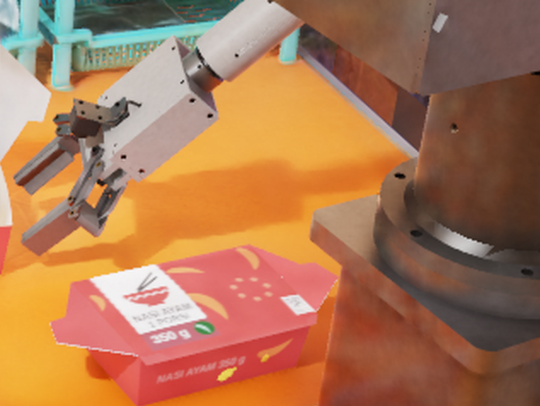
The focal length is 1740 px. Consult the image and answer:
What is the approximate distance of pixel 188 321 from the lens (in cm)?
138.6

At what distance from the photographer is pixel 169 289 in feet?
4.665

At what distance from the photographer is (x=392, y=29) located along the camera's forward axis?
2.411 ft

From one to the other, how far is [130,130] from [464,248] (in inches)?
24.40

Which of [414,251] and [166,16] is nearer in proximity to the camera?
[414,251]

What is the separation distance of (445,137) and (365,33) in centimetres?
15.5

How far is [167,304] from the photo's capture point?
1.402m

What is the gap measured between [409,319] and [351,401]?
0.099 meters

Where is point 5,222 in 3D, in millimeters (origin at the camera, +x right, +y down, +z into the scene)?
(-232, 17, 1516)

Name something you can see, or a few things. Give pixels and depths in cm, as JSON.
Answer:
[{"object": "red food box", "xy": [157, 343], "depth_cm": 135.6}]

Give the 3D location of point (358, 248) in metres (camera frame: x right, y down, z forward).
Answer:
(0.047, 0.024, 0.936)

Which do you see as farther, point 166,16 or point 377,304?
point 166,16

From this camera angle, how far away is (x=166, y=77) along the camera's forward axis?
1483 mm

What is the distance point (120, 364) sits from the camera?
54.25 inches

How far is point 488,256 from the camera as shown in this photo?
89.6cm

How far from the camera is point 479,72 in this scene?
0.746m

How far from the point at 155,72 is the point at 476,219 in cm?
65.0
